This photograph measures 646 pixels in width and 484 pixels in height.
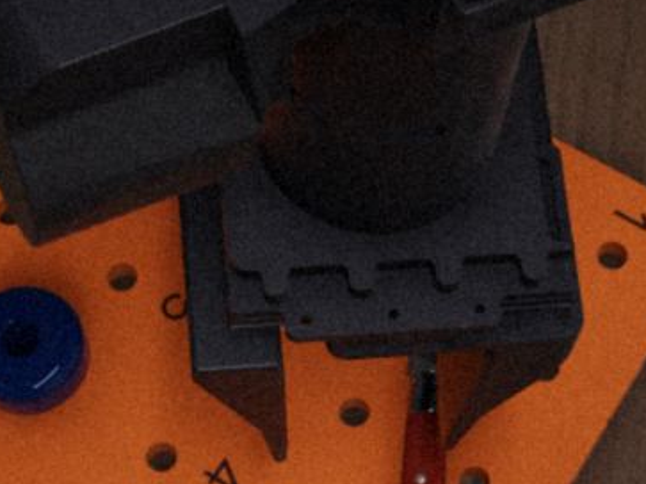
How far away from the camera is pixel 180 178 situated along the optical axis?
48.7cm

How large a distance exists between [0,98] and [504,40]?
0.106 metres

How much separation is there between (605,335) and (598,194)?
1.71 inches

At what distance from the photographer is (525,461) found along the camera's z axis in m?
0.701

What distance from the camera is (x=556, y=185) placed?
598 millimetres

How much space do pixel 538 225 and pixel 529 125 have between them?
2.5 centimetres

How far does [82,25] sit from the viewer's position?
0.451m

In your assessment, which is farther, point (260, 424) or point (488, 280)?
point (260, 424)

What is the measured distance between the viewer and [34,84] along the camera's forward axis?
448 millimetres

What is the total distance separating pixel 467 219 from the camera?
0.574 metres

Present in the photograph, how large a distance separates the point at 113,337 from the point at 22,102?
0.885 ft

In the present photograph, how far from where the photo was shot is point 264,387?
595 millimetres

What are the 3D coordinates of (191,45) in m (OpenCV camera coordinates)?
(-0.024, -0.037, 0.462)

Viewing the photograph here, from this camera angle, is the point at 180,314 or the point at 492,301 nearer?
the point at 492,301

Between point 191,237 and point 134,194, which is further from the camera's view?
point 191,237

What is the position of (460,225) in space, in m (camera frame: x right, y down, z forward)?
(0.032, -0.004, 0.574)

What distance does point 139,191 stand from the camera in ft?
1.583

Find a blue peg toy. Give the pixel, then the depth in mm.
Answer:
(50, 356), 672 mm
